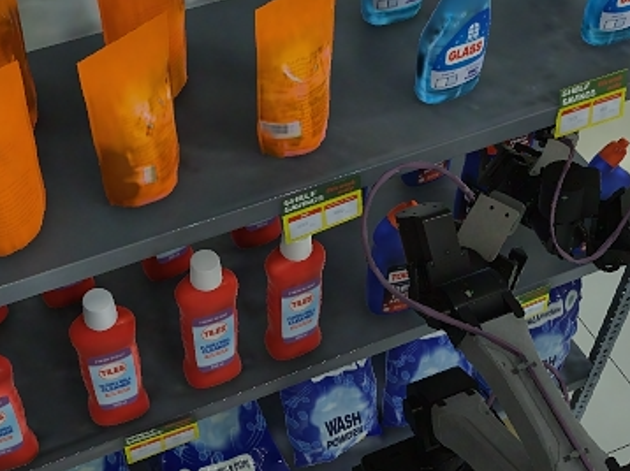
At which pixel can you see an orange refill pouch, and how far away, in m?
(301,85), 1.090 m

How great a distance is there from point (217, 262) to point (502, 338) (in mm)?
375

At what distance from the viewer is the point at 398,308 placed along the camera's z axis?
1.487 meters

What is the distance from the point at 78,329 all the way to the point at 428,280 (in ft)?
1.413

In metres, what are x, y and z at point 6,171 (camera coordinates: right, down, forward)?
(-0.317, -0.066, 0.986)

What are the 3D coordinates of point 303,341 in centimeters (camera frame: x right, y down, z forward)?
(-1.7, 15.1, 141.6)

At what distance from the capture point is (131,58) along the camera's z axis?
99.1cm

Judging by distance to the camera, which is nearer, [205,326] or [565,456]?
[565,456]

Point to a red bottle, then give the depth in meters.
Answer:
(104, 348), 1.218 meters

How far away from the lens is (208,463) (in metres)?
1.580

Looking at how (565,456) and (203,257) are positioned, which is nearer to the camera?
(565,456)

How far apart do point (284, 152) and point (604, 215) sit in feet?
1.463

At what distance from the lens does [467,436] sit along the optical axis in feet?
3.759

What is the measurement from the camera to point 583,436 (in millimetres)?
986

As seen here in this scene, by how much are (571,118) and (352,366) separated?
0.577 metres

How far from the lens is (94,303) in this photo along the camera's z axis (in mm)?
1177

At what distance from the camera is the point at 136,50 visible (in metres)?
0.993

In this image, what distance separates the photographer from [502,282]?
1062 mm
